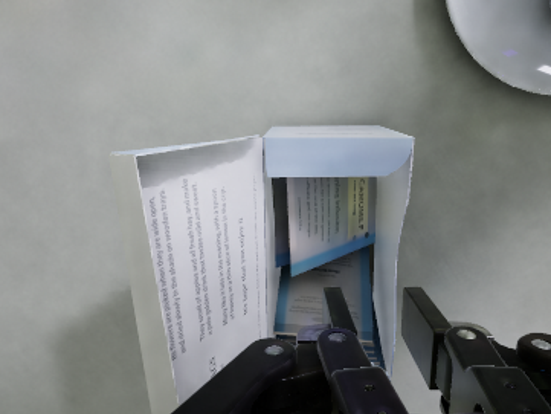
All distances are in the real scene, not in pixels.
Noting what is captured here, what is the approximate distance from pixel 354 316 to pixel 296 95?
137mm

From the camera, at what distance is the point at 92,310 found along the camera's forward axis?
0.314 metres

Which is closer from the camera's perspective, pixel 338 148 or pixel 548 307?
pixel 338 148

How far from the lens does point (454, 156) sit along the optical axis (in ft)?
0.860

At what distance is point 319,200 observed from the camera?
9.09 inches

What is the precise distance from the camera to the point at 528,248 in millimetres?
270

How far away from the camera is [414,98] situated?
257 millimetres

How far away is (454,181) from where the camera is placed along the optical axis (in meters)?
0.265

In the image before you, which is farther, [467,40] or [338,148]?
[467,40]

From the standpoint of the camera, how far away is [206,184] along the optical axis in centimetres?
17.1

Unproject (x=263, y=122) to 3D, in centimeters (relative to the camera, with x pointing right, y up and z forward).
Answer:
(-0.7, 5.2, 27.0)

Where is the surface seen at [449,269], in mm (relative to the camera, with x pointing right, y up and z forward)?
(118, -43, 279)

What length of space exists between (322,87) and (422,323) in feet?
0.546

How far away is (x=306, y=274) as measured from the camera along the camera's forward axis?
254mm

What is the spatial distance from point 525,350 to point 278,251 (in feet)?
0.460

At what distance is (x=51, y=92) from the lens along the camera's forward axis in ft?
0.916

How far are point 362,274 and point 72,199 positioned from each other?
200 millimetres

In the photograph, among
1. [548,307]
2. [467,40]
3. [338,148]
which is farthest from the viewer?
[548,307]

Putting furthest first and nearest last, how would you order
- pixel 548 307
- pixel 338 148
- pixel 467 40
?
pixel 548 307, pixel 467 40, pixel 338 148

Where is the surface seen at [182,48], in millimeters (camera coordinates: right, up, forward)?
(-55, 96, 264)

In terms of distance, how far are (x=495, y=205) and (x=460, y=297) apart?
0.067 meters

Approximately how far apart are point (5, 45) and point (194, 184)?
0.196m
